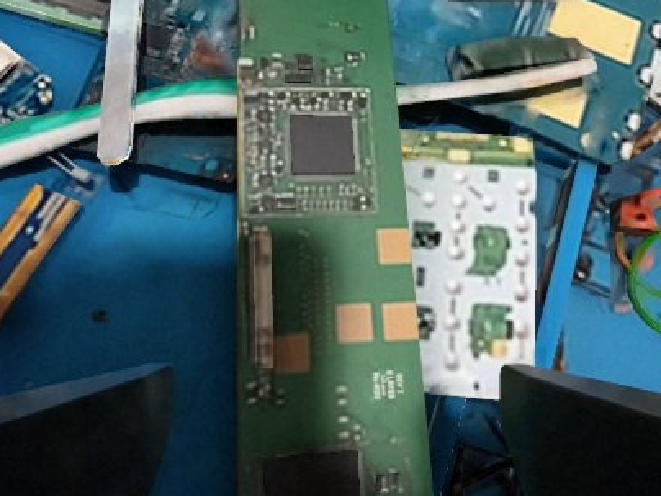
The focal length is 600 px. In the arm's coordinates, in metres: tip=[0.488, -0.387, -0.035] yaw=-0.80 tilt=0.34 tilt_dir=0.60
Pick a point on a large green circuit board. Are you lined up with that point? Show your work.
Large green circuit board: at (326, 236)
Where the gripper would land: (328, 396)
Gap right in the picture ≈ 0.000 m
Gap up in the picture ≈ 0.034 m
Picture right, in the arm's axes = (cos(yaw), sin(yaw)) = (cos(-0.80), sin(-0.80)) = (0.697, -0.717)
Picture up, in the arm's axes = (-sin(yaw), cos(yaw)) = (0.717, 0.697)
Move = gap right * picture right + gap up * picture up = 0.000 * (0.697, -0.717) + 0.034 * (0.717, 0.697) = (0.024, 0.024) m
New position = tip + move = (0.488, -0.387) + (0.024, 0.024) = (0.512, -0.363) m
Distance to move = sqrt(0.024^2 + 0.024^2) = 0.034 m
Lined up (within 0.02 m)? 0.034 >= 0.02, so no
